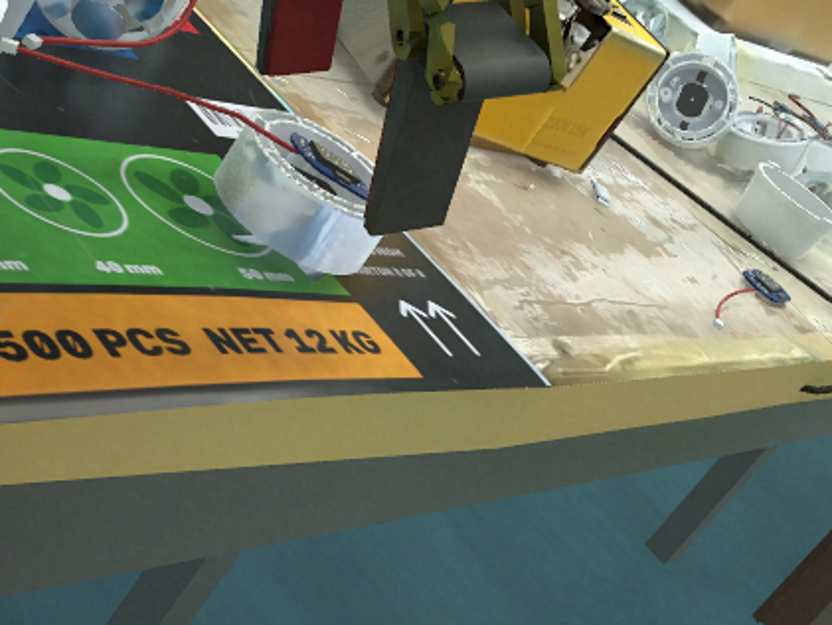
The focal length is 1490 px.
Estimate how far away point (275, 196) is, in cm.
42.7
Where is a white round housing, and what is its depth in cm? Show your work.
Location: (692, 76)
Endpoints: (692, 51), (692, 148)
Apparent span = 148 - 51 = 97 px
Real span ≈ 5.7 cm
Depth = focal length * real span / apparent span = 1490 * 5.7 / 97 = 87.6 cm
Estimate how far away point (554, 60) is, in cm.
35.8
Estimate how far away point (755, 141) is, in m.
0.867
